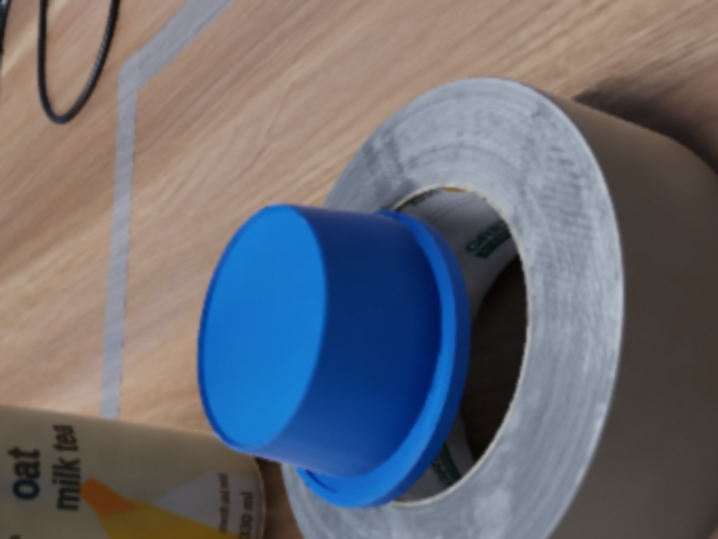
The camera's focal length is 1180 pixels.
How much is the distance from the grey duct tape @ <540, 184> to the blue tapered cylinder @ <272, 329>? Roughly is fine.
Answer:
3in
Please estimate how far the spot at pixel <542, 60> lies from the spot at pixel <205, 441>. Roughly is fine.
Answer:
7in
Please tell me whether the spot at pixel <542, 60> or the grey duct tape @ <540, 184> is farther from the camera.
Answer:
the spot at pixel <542, 60>
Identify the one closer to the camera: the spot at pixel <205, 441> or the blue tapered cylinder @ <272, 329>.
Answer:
the blue tapered cylinder @ <272, 329>
